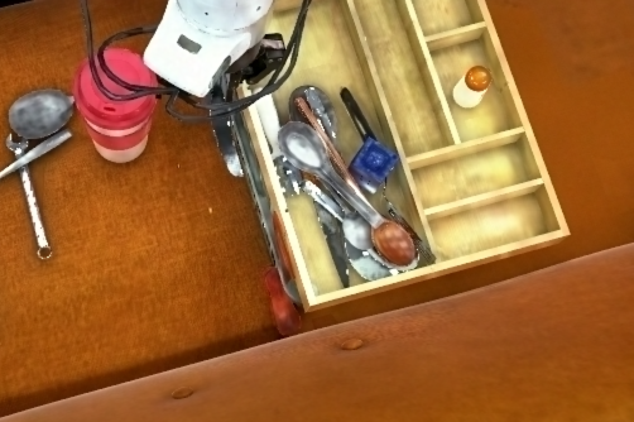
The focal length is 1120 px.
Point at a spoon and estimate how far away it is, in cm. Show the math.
Pixel: (294, 138)
Endpoints: (282, 126), (380, 224)
Apparent size = √((380 - 282)² + (224 - 126)²) = 139 px
Actual size ≈ 15.7 cm
Distance = focal length · actual size / apparent size = 1120 · 15.7 / 139 = 126.5 cm
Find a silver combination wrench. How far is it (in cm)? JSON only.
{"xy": [28, 181], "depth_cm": 140.1}
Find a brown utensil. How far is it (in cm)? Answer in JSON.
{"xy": [397, 249], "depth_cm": 124.5}
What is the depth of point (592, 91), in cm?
144.7
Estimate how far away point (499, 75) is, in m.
1.29
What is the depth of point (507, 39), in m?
1.46
